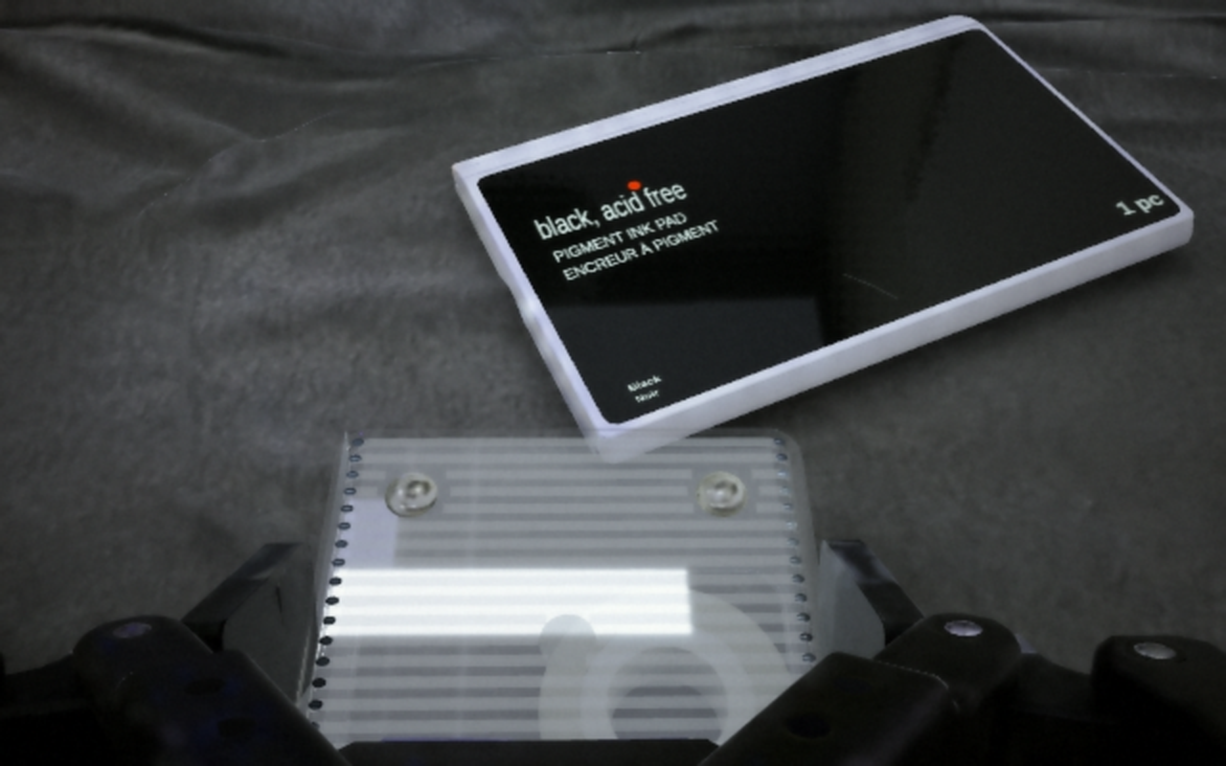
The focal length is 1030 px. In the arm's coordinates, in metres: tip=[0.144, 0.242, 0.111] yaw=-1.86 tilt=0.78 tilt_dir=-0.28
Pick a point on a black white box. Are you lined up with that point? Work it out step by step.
Black white box: pixel (845, 177)
Going straight down, the gripper lands at: (581, 695)
Offset right in the image ≈ 0.077 m
Offset up in the image ≈ 0.161 m
Image right, in the arm's axes = (cos(yaw), sin(yaw)) = (cos(-1.86), sin(-1.86)) = (-0.285, -0.958)
Image up, in the arm's axes = (-sin(yaw), cos(yaw)) = (0.958, -0.285)
Move = offset right × image right + offset up × image up = 0.077 × (-0.285, -0.958) + 0.161 × (0.958, -0.285) = (0.132, -0.120) m
Goal = tip + move = (0.144, 0.242) + (0.132, -0.120) = (0.276, 0.122) m
Distance to move = √(0.132² + (-0.120)²) = 0.178 m
Lined up (within 0.02 m)? 0.178 ≥ 0.02, so no
